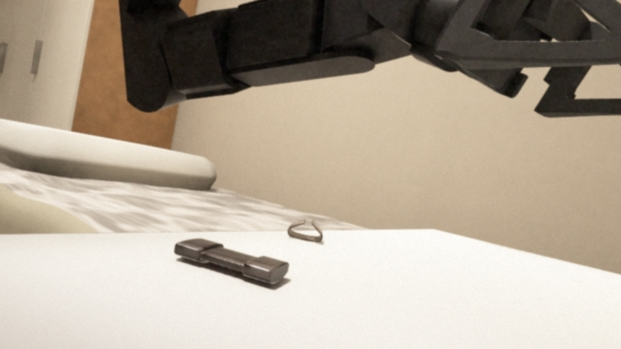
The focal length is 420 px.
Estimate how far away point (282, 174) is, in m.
1.650
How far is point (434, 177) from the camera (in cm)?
129.7
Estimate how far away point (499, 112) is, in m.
1.204
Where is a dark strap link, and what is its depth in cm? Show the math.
Location: (224, 258)
Edge pixels: (175, 243), (286, 274)
Span in the image = sqrt((286 - 175)^2 + (274 - 243)^2) = 115 px
Physical span: about 2.1 cm
Distance from the camera = focal length * physical span / span in the image = 420 * 2.1 / 115 = 7.7 cm
